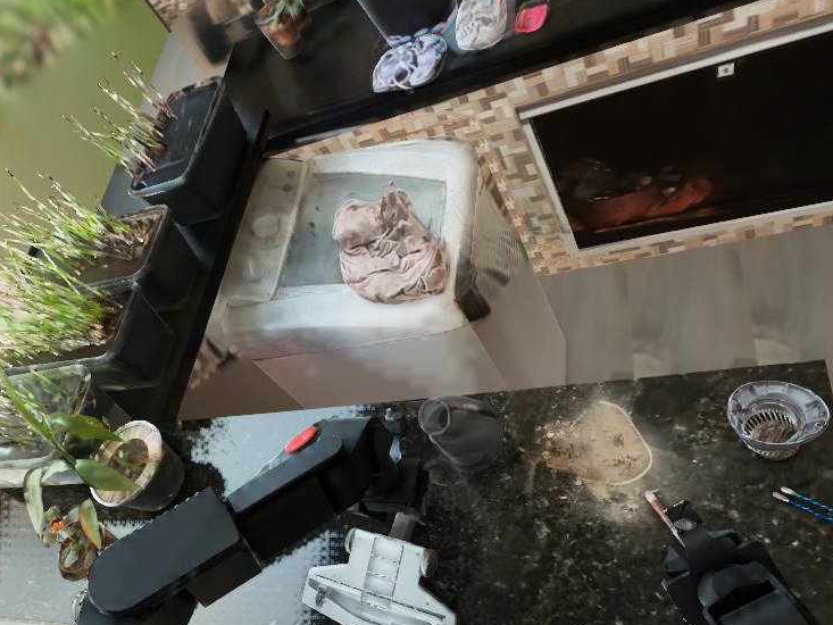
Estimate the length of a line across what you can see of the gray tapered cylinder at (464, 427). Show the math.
Real size ≈ 9.5 cm
Edges: (436, 447), (493, 408)
Size in pixels = √((493 - 436)² + (447 - 408)²) = 69 px
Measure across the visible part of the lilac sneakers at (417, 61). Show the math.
Real size ≈ 18.9 cm
Edges: (372, 81), (446, 50)
Size in pixels = √((446 - 372)² + (81 - 50)²) = 80 px
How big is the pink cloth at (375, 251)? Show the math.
Real size ≈ 19.8 cm
Edges: (341, 260), (432, 238)
Size in pixels = √((432 - 341)² + (260 - 238)²) = 94 px
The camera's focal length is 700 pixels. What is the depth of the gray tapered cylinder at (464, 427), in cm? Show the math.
Distance = focal length · real size / size in pixels = 700 · 9.5 / 69 = 96.4 cm
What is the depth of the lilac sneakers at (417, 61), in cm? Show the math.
Distance = focal length · real size / size in pixels = 700 · 18.9 / 80 = 165.4 cm
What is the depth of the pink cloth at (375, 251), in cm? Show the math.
Distance = focal length · real size / size in pixels = 700 · 19.8 / 94 = 147.4 cm
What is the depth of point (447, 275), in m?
1.395
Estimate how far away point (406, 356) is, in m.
1.528
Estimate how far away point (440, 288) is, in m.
1.383
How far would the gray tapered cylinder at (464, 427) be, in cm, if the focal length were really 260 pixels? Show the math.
Distance = focal length · real size / size in pixels = 260 · 9.5 / 69 = 35.8 cm
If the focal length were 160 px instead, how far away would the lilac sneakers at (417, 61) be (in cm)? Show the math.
Distance = focal length · real size / size in pixels = 160 · 18.9 / 80 = 37.8 cm
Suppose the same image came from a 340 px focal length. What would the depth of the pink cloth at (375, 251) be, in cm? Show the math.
Distance = focal length · real size / size in pixels = 340 · 19.8 / 94 = 71.6 cm
